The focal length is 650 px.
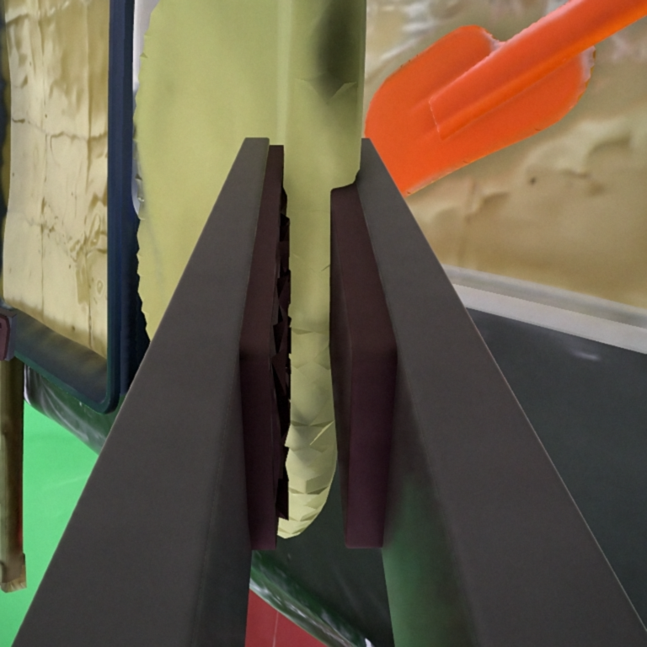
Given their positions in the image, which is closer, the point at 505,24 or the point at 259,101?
the point at 259,101

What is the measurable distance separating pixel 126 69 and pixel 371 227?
1.078 ft

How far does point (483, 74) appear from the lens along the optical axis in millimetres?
202

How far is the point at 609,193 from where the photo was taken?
0.629 feet

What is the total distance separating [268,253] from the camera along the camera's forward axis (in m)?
0.06

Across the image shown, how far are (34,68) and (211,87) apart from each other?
41.6cm

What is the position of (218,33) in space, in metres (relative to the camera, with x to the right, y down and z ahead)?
(-0.022, -0.060, 0.133)

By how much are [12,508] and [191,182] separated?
1.891 feet

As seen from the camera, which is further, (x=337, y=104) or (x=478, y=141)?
(x=478, y=141)

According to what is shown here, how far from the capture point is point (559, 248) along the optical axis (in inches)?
8.01

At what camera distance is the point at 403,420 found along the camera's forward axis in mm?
41

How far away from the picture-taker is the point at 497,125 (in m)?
0.20

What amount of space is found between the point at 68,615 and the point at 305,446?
6.3cm

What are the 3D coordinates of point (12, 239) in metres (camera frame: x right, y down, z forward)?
(-0.255, -0.069, 0.532)

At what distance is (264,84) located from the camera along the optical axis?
12.4 cm

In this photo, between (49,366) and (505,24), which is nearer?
(505,24)

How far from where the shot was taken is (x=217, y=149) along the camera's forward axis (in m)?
0.15

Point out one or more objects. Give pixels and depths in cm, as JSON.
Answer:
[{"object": "clear plastic box", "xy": [543, 302], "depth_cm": 19.6}, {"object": "orange spatula", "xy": [484, 112], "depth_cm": 20.6}]
